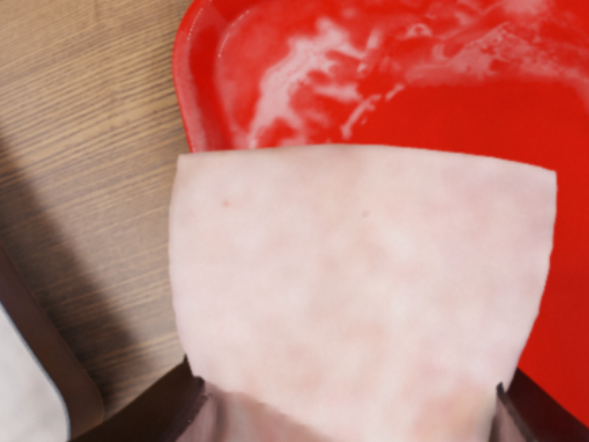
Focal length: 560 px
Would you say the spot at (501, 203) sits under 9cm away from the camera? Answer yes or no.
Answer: yes
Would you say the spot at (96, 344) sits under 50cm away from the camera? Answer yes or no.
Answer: yes
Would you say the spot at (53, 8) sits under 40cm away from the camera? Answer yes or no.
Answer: yes
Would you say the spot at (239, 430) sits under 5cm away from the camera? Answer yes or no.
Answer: no
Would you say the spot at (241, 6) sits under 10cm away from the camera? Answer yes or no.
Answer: no
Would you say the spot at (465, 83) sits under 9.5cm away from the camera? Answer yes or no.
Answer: no
